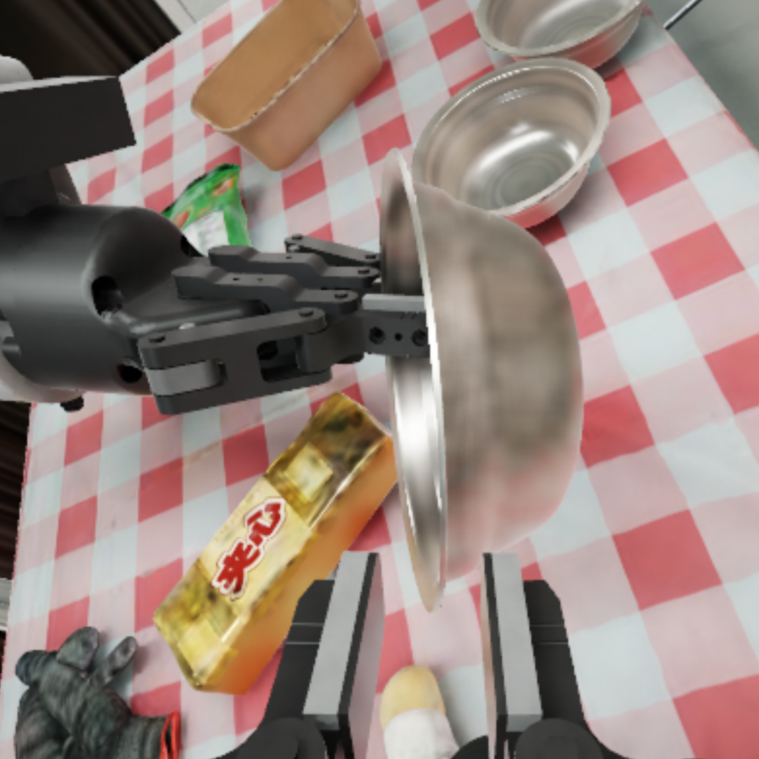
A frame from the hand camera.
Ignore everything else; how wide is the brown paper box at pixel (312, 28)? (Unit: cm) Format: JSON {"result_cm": 15.4}
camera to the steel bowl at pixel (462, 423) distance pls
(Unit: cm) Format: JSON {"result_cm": 14.4}
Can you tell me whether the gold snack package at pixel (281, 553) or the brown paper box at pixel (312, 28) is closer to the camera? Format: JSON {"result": "gold snack package"}
